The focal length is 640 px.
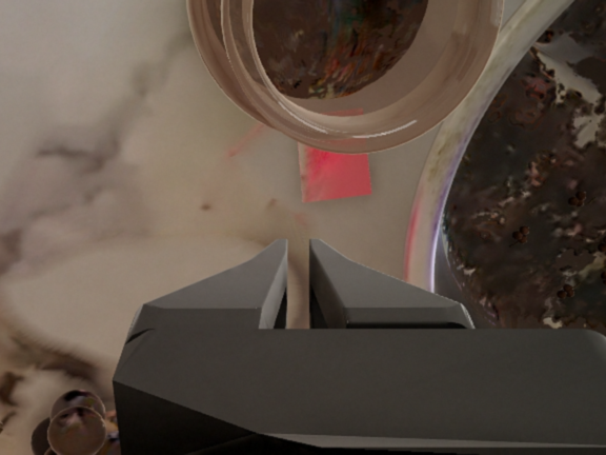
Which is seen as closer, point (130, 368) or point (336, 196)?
point (130, 368)

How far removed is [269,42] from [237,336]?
135mm

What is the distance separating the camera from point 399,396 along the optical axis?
0.08 meters

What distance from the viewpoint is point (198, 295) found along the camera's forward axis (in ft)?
0.34

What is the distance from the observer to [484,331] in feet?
0.30

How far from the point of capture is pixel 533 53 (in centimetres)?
27.9

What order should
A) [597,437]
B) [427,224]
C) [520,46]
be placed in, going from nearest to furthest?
1. [597,437]
2. [520,46]
3. [427,224]

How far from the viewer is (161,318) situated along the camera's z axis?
0.302ft

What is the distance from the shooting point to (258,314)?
0.307 feet

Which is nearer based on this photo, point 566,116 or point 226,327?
point 226,327

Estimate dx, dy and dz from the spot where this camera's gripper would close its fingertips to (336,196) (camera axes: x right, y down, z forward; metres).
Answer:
(0.017, -0.023, 0.128)

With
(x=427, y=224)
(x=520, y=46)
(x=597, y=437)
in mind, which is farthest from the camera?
(x=427, y=224)

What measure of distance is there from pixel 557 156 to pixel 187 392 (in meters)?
0.26

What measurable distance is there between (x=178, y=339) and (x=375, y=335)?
0.091 feet

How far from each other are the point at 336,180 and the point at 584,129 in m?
0.12

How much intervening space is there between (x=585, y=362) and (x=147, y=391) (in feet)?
0.19

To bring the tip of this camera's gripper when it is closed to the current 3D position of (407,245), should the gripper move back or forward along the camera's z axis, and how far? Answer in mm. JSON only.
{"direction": "forward", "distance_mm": 62}

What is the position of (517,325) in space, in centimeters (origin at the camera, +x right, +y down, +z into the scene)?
(11.4, 5.3, 34.2)

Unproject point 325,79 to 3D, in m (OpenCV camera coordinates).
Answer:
(0.007, -0.049, 0.212)

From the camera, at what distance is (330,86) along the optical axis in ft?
0.70

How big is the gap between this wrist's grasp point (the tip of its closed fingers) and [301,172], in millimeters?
123

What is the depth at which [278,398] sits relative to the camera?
0.08 m

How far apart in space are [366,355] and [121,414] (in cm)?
3.4

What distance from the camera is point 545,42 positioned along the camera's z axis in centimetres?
27.8

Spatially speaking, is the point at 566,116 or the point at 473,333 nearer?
the point at 473,333

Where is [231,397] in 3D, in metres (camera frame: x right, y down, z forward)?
(-0.009, 0.022, 0.083)

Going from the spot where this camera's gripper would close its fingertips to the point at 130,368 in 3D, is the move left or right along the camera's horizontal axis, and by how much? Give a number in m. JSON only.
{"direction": "left", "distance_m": 0.022}
